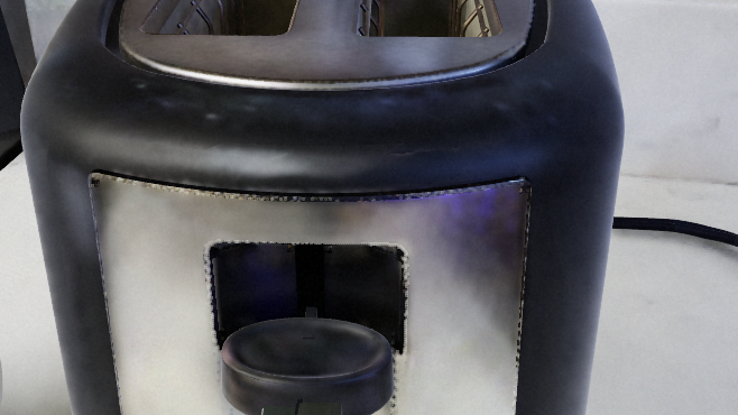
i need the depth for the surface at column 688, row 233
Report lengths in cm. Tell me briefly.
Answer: 50.6 cm from the camera.
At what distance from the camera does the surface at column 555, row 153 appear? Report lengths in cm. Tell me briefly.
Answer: Looks like 19.0 cm.
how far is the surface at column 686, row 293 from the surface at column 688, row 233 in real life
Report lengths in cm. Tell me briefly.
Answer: Roughly 5.3 cm in a straight line.
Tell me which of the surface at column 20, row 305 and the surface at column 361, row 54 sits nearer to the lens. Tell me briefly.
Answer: The surface at column 361, row 54 sits closer.
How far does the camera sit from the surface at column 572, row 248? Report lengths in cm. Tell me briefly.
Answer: 20.4 cm or so.
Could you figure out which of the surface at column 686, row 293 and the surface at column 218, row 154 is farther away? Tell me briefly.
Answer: The surface at column 686, row 293, I'd say.
